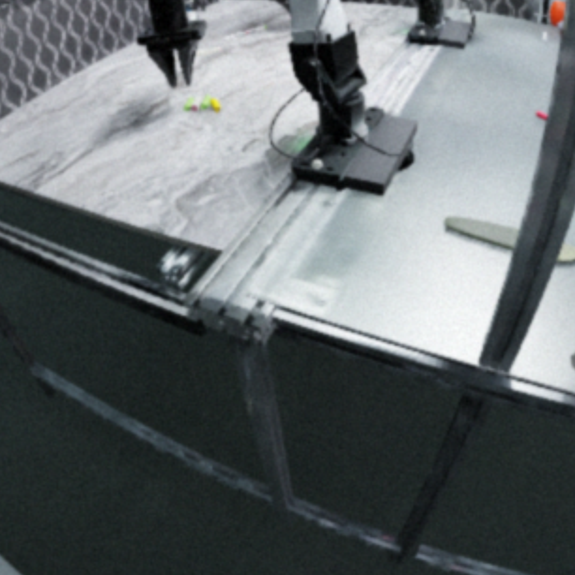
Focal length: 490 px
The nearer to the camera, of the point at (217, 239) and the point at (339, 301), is the point at (339, 301).
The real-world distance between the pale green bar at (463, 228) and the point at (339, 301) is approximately 17.0 cm.
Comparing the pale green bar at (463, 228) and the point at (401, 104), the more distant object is the point at (401, 104).
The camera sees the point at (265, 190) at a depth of 61.5 cm.
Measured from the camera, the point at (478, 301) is 45.3 cm away.
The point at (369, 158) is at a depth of 60.9 cm.
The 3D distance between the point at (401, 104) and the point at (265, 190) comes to 31.2 cm.
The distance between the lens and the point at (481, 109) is 73.0 cm.
